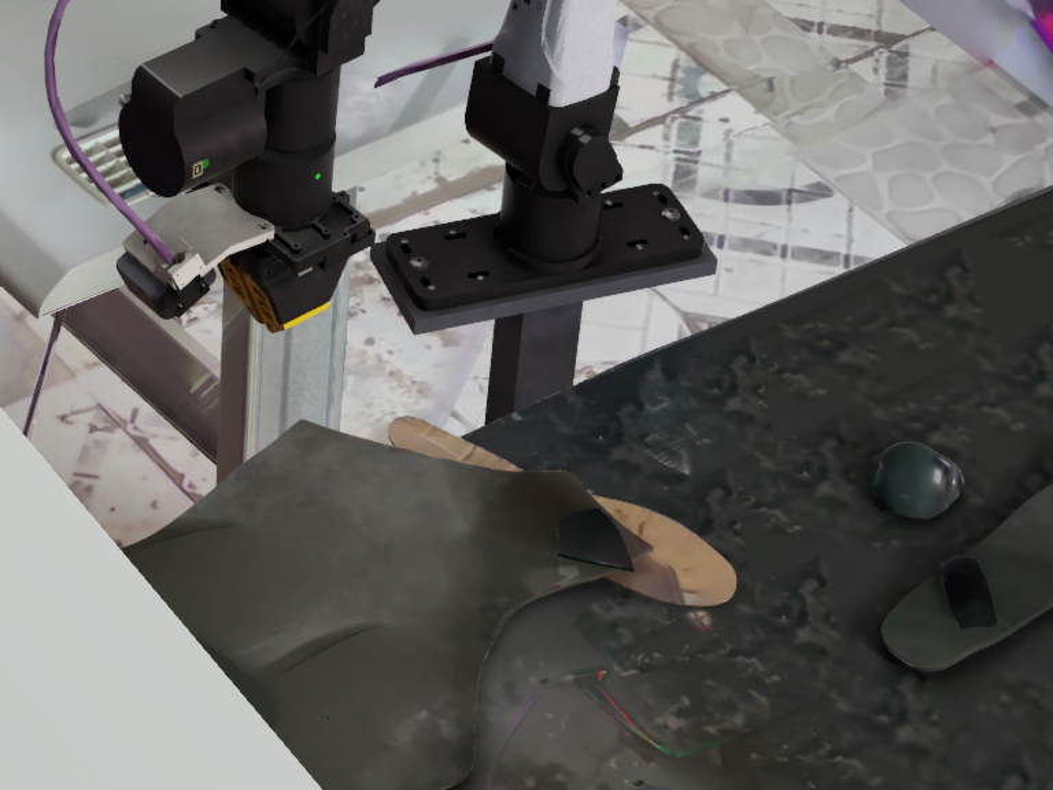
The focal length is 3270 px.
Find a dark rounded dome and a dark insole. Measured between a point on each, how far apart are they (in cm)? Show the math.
Dark rounded dome: pixel (900, 482), depth ≈ 196.9 cm
Dark insole: pixel (1026, 565), depth ≈ 193.4 cm
Difference in the image plane ≈ 8.6 cm
Depth difference = 196.9 - 193.4 = 3.5 cm
Total distance = √(difference in the image plane² + depth difference²) = √(8.6² + 3.5²) = 9.3 cm
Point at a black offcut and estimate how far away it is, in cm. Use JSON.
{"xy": [972, 591], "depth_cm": 190.8}
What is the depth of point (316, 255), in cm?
183.9
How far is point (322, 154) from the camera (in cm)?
183.2
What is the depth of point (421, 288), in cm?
205.1
